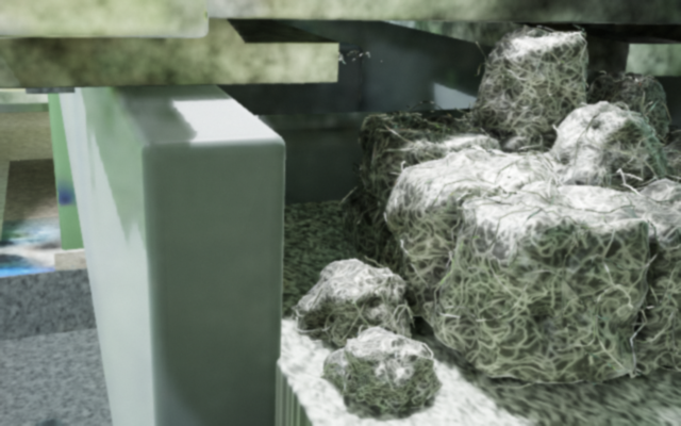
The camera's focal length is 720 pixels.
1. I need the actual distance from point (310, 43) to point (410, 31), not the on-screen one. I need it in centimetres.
The direct distance between point (310, 43) and point (410, 31) works out to 42.3 centimeters.
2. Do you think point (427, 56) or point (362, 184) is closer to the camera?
Comparing point (427, 56) with point (362, 184), the nearer to the camera is point (362, 184).
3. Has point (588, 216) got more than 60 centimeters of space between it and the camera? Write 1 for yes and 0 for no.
0
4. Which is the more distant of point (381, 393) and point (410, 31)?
Given point (381, 393) and point (410, 31), the farther one from the lens is point (410, 31).
